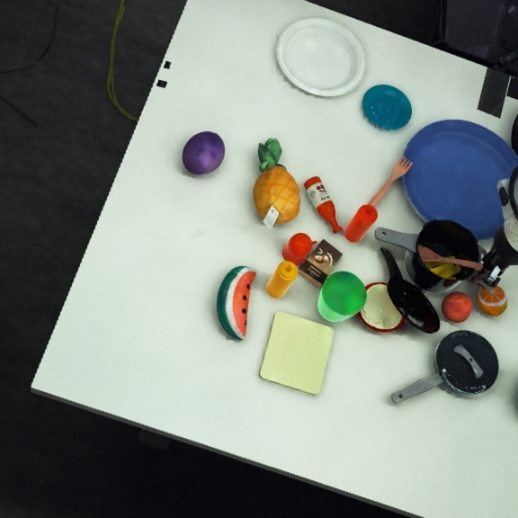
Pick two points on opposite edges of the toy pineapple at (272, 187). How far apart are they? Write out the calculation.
Real size ≈ 13.5 cm
Endpoints: (258, 154), (288, 222)
Size in the image = √((288 - 258)² + (222 - 154)²) = 74 px
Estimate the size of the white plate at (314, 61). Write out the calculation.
Real size ≈ 17.7 cm
Endpoints: (276, 57), (366, 57)
Size in the image = 366 - 276 = 90 px
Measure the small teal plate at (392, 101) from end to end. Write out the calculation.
Real size ≈ 9.9 cm
Endpoints: (369, 89), (405, 125)
Size in the image = √((405 - 369)² + (125 - 89)²) = 51 px
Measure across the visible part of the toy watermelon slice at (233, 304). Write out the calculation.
Real size ≈ 11.9 cm
Endpoints: (228, 333), (240, 266)
Size in the image = √((240 - 228)² + (333 - 266)²) = 68 px
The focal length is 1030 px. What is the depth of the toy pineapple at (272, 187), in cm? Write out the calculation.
Depth = focal length · real size / size in the image = 1030 · 13.5 / 74 = 187.9 cm
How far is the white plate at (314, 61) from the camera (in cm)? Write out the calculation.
Depth = focal length · real size / size in the image = 1030 · 17.7 / 90 = 202.6 cm
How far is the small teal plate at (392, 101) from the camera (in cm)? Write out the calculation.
Depth = focal length · real size / size in the image = 1030 · 9.9 / 51 = 199.9 cm
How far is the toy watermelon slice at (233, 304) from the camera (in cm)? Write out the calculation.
Depth = focal length · real size / size in the image = 1030 · 11.9 / 68 = 180.2 cm
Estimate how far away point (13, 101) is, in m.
2.677
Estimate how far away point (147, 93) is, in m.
2.769
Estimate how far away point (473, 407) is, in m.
1.770
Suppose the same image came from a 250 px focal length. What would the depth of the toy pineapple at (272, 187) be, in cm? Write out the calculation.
Depth = focal length · real size / size in the image = 250 · 13.5 / 74 = 45.6 cm
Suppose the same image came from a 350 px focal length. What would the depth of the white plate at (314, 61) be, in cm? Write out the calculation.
Depth = focal length · real size / size in the image = 350 · 17.7 / 90 = 68.8 cm
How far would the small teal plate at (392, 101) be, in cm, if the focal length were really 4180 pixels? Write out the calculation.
Depth = focal length · real size / size in the image = 4180 · 9.9 / 51 = 811.4 cm
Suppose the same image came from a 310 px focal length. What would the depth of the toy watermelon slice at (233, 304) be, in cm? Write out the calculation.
Depth = focal length · real size / size in the image = 310 · 11.9 / 68 = 54.2 cm
